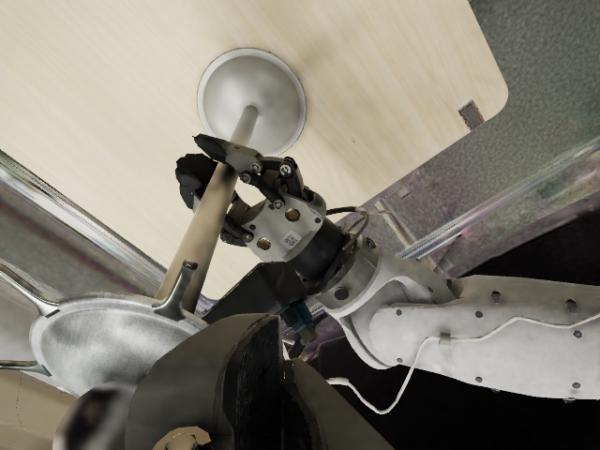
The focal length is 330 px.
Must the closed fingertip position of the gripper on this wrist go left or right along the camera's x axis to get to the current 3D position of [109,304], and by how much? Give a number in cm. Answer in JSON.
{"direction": "left", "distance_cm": 5.9}

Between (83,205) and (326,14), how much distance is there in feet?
1.525

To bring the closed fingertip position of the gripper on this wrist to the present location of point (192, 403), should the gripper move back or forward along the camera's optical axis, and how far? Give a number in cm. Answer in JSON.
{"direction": "back", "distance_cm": 4.8}

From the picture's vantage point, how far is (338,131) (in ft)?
1.561

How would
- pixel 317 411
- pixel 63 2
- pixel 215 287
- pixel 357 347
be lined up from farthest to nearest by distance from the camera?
1. pixel 215 287
2. pixel 63 2
3. pixel 357 347
4. pixel 317 411

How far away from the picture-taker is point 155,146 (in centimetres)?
48.9

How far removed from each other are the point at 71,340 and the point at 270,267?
0.106m

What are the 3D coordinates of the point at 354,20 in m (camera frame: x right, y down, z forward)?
(0.066, -0.245, 0.401)

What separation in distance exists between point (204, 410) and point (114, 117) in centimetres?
50.6

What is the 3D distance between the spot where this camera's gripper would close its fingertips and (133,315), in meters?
0.054

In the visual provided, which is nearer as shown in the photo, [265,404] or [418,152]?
[265,404]

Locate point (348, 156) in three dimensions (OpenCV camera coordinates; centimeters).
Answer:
(7.2, -10.2, 49.6)

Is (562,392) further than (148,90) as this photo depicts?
No

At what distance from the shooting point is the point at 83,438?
0.101 meters

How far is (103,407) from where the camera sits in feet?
0.352

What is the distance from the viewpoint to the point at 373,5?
1.289 ft

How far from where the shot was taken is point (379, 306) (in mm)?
317

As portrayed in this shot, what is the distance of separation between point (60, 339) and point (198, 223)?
0.322 ft

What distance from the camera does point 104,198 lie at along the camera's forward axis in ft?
1.760

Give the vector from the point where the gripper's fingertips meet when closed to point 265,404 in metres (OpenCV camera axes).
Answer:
(-0.004, -0.003, -0.028)

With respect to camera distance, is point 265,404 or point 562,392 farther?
point 562,392

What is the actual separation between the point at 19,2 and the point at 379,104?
1.482 ft

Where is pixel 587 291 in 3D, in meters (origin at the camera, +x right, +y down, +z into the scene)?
(0.226, 0.052, 0.263)

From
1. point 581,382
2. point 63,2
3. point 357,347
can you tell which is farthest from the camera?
point 63,2

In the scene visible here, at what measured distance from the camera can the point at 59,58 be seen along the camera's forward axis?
42.5cm

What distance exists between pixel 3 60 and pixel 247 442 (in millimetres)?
570

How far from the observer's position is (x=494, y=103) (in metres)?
0.454
